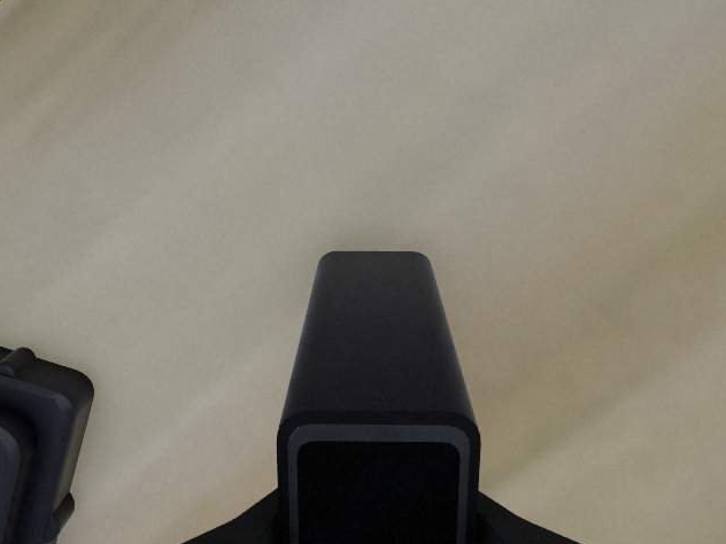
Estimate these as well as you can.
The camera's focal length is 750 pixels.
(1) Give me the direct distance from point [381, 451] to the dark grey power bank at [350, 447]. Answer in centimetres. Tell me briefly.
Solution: Approximately 0.5 cm.
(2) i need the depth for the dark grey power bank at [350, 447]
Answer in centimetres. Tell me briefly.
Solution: 12.4 cm or so.
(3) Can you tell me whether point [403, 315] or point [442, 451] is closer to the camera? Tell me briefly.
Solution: It looks like point [442, 451] is nearer.
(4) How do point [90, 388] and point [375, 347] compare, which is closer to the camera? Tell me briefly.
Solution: That's point [375, 347].
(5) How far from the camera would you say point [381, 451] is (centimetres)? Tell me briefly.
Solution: It's 12.4 cm away.
